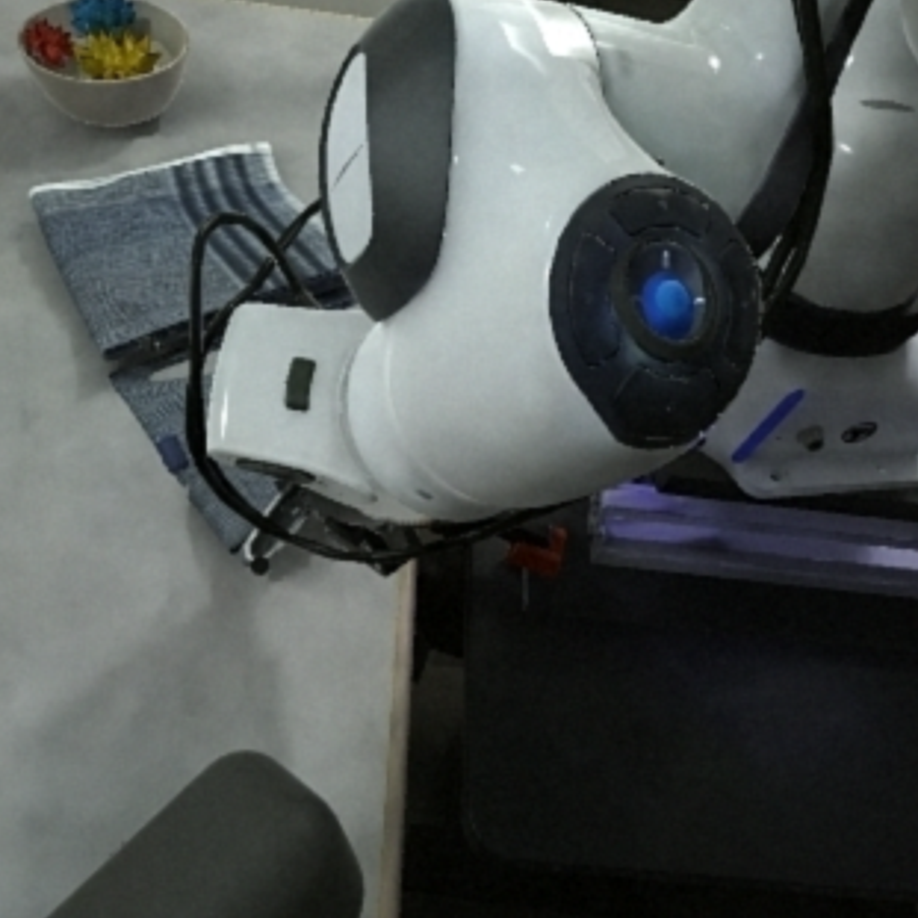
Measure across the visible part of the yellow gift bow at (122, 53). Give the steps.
True size ≈ 6.2 cm
Edge pixels: (79, 59), (150, 50)
Apparent size = √((150 − 79)² + (59 − 50)²) = 72 px
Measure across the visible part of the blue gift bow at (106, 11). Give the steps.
True size ≈ 5.5 cm
Edge pixels: (71, 11), (132, 11)
Apparent size = 132 − 71 = 61 px
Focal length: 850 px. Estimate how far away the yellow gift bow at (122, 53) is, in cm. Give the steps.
Distance from the camera = focal length × true size / apparent size = 850 × 6.2 / 72 = 73.2 cm
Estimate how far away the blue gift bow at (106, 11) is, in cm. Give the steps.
Distance from the camera = focal length × true size / apparent size = 850 × 5.5 / 61 = 76.6 cm
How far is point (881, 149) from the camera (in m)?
0.431
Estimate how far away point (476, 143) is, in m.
0.244
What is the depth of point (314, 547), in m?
0.391
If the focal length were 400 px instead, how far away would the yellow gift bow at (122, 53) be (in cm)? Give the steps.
Distance from the camera = focal length × true size / apparent size = 400 × 6.2 / 72 = 34.4 cm
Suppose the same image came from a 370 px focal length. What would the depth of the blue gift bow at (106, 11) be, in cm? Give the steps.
Distance from the camera = focal length × true size / apparent size = 370 × 5.5 / 61 = 33.4 cm
